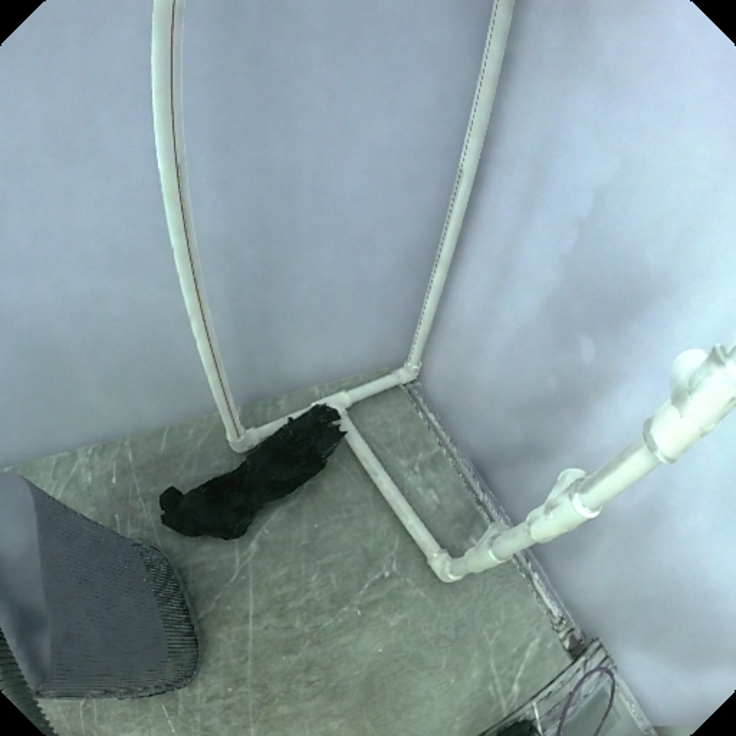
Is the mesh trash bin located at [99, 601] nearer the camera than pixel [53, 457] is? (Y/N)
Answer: Y
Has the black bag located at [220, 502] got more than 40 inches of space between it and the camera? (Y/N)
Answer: N
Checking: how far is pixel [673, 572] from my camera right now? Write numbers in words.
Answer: Ten inches
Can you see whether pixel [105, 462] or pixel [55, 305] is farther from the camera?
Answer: Pixel [105, 462]
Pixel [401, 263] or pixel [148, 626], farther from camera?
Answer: Pixel [401, 263]
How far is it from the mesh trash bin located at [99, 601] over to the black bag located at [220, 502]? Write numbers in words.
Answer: Eleven inches
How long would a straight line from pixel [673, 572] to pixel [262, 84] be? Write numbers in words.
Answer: Thirty-one inches
